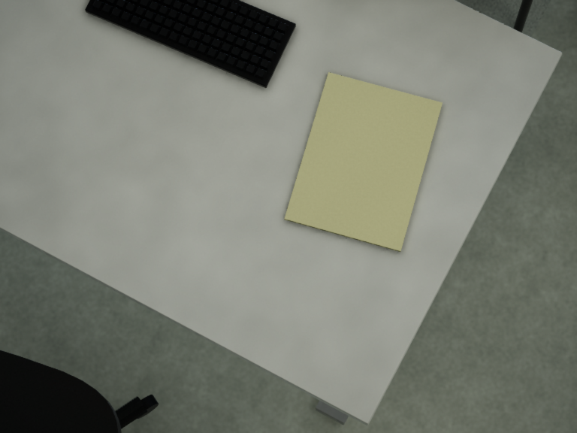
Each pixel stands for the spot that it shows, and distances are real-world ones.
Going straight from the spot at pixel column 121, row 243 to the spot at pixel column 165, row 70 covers 0.33 m.
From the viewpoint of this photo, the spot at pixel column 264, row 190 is 2.68 m away.
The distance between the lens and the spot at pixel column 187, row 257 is 2.66 m.
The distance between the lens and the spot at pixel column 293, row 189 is 2.67 m.
